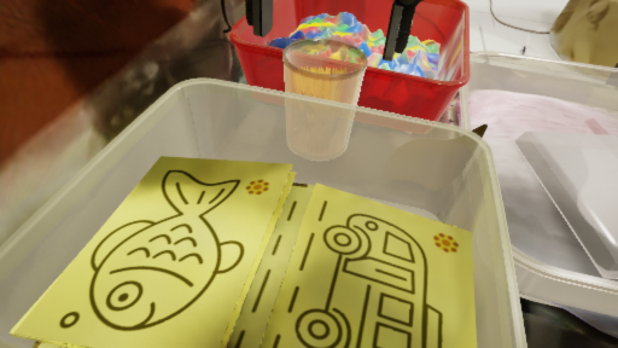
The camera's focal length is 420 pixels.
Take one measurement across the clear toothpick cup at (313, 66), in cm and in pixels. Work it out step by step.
Actual size ~ 5.6 cm
Edges: (282, 60), (363, 76)
Size in the image = sqrt((363 - 282)**2 + (76 - 60)**2) = 83 px
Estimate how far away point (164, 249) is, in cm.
19.1
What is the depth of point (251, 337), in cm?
15.8
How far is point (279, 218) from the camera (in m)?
0.211
